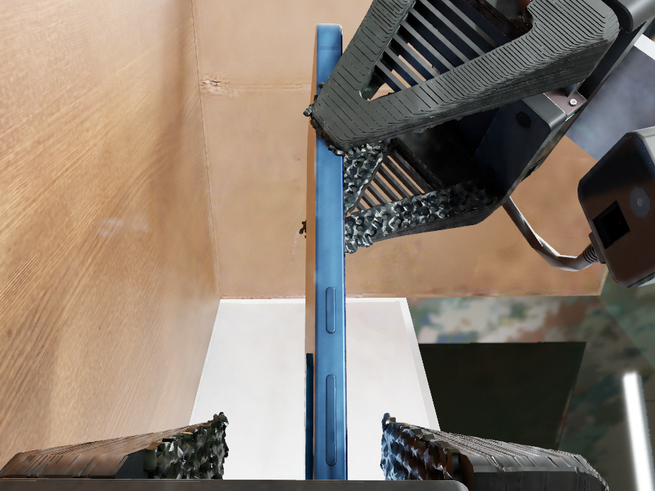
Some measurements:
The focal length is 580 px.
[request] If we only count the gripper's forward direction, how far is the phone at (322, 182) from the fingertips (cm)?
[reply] 1.0
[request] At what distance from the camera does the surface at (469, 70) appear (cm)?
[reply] 15.7
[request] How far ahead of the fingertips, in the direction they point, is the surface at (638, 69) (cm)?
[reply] 4.9
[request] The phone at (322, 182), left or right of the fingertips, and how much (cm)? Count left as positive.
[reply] -0.6
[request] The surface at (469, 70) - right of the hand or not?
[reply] yes
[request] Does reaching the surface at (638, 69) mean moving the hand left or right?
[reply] right
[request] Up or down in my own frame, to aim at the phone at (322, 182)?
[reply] up
